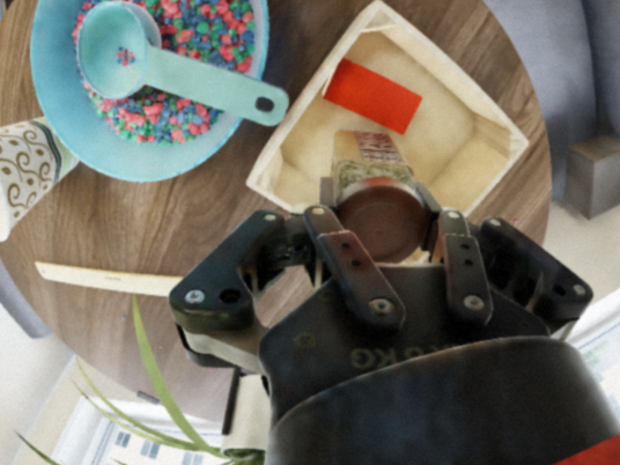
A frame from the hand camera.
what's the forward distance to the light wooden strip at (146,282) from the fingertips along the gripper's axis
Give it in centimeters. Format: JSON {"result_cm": 7.5}
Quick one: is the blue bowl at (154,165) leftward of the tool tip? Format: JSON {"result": true}
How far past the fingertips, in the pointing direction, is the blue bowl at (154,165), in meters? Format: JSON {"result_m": 0.020}
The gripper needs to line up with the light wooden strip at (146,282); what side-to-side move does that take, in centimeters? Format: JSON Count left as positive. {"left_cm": 21.5}
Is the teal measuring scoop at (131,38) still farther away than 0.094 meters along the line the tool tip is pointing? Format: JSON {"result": false}
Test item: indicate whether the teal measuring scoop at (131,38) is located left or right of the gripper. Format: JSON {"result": "left"}
